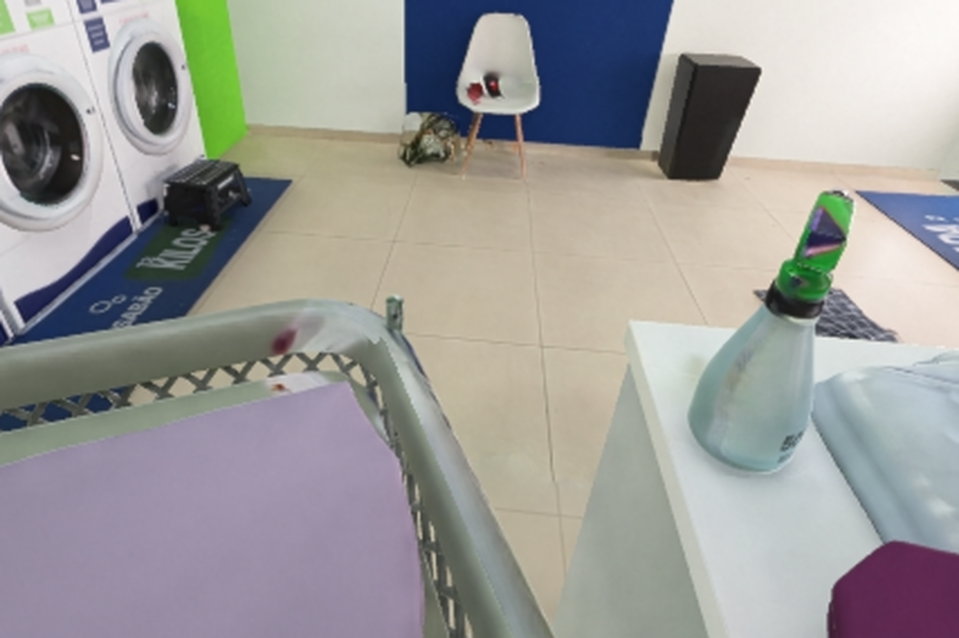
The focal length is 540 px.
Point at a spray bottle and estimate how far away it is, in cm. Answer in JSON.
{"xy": [742, 434], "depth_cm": 41.8}
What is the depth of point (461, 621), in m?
0.485
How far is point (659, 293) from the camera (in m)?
2.070
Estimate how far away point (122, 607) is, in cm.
37.3
